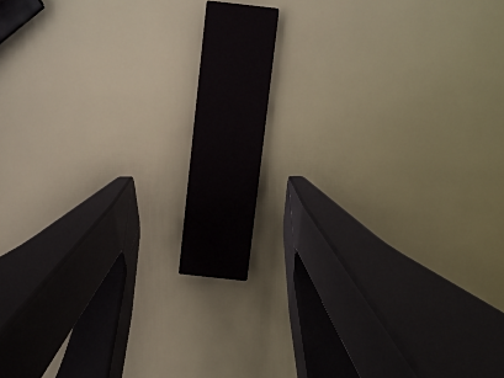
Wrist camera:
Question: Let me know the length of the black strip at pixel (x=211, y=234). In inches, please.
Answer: 2 inches

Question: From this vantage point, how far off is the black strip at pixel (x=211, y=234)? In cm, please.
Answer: 10 centimeters

